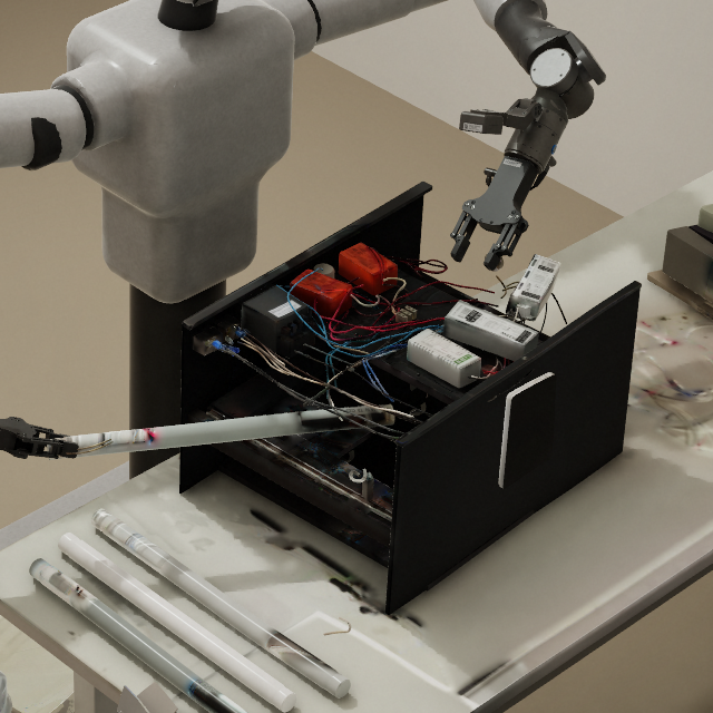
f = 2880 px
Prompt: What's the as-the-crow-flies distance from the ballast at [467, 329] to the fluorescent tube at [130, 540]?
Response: 0.48 meters

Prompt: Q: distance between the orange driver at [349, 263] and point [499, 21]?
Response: 0.47 meters

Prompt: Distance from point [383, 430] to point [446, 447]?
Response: 0.36 meters

